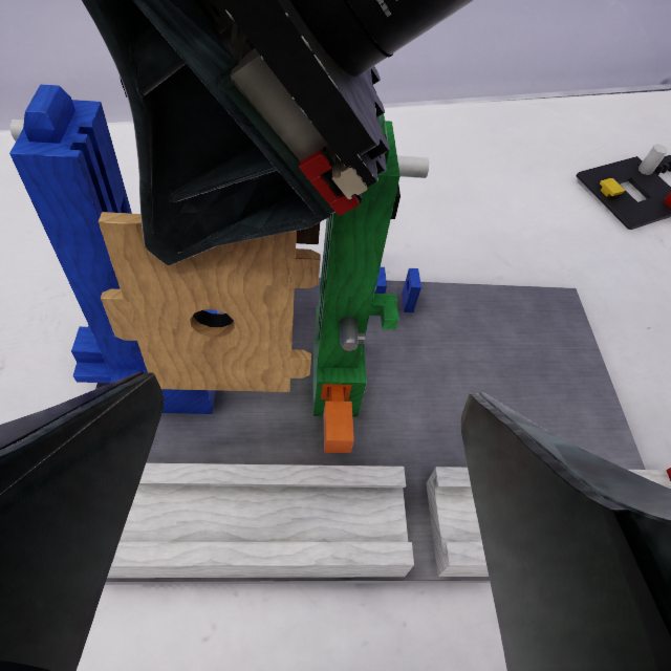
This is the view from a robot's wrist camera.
Compare the depth of the surface at (x=46, y=485) and the surface at (x=493, y=449); which is closer to the camera?
The surface at (x=46, y=485)
Which one is less deep in the scene, the surface at (x=481, y=304) or the surface at (x=100, y=206)?
The surface at (x=100, y=206)
hey which is further back, the surface at (x=642, y=416) or the surface at (x=658, y=600)
The surface at (x=642, y=416)
